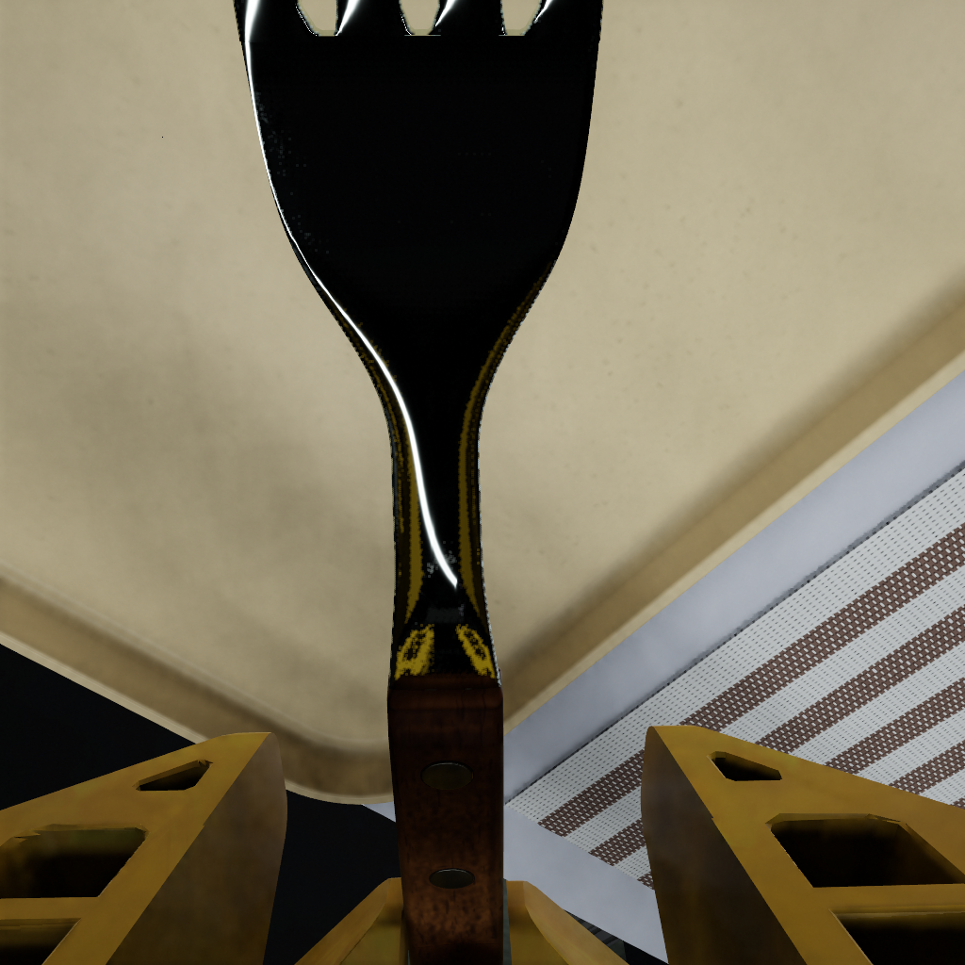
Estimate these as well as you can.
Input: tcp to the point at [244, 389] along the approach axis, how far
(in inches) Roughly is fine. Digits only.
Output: 4
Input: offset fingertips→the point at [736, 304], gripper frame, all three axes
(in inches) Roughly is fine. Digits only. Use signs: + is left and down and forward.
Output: [-2, -1, +4]
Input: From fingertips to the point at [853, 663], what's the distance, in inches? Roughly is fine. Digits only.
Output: 6
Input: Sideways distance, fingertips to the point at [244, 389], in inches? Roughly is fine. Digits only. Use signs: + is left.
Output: +2
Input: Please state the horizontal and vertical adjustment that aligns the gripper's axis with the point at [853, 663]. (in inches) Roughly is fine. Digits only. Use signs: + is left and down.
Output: [-4, +3]
